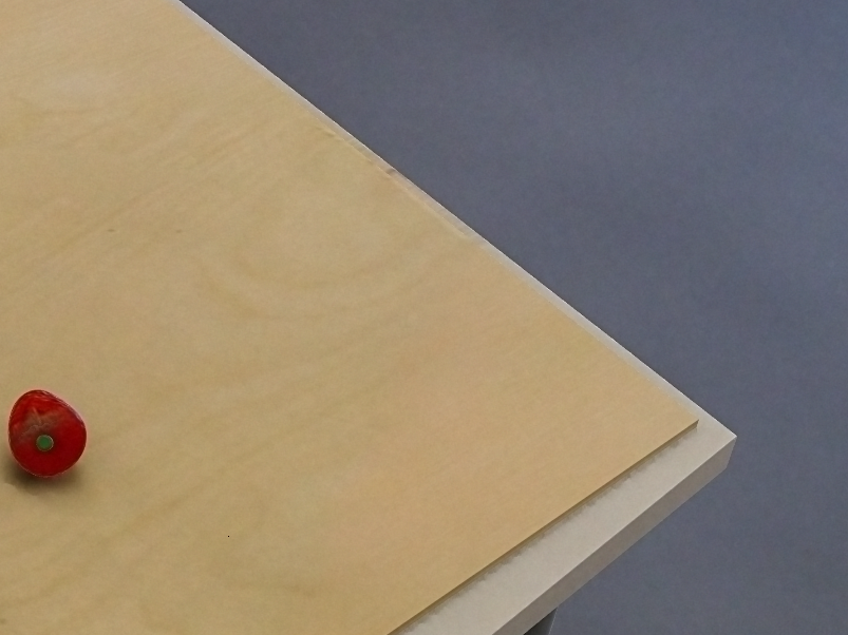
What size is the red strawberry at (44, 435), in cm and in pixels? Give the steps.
Actual size ~ 4.4 cm
Opposite edges: (13, 403), (73, 464)
Apparent size = sqrt((73 - 13)**2 + (464 - 403)**2) = 86 px
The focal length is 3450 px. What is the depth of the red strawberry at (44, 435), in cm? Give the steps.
Distance = focal length * actual size / apparent size = 3450 * 4.4 / 86 = 176.5 cm
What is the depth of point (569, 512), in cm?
184.0
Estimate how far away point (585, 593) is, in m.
2.93
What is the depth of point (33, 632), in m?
1.68
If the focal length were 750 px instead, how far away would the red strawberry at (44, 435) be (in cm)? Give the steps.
Distance = focal length * actual size / apparent size = 750 * 4.4 / 86 = 38.4 cm
